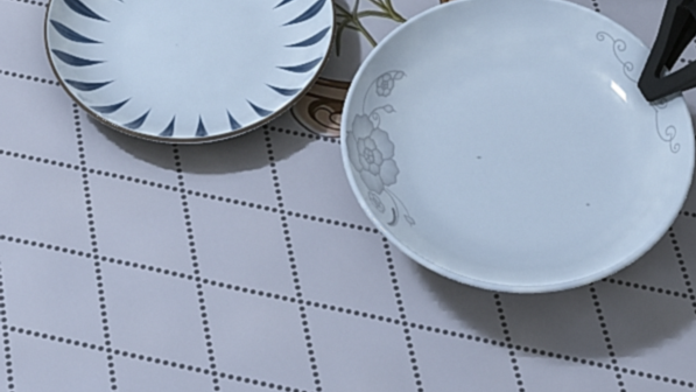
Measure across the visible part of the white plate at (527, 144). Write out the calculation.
Physical span ≈ 21.1 cm
Edge pixels: (340, 142), (694, 142)
Span in the image = 694 - 340 = 354 px
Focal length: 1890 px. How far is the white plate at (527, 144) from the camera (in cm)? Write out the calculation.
Depth = focal length * physical span / span in the image = 1890 * 21.1 / 354 = 112.7 cm
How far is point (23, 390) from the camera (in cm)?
108.9
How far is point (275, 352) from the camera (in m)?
1.11
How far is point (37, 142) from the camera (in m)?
1.18
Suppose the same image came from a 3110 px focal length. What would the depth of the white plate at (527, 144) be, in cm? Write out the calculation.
Depth = focal length * physical span / span in the image = 3110 * 21.1 / 354 = 185.4 cm
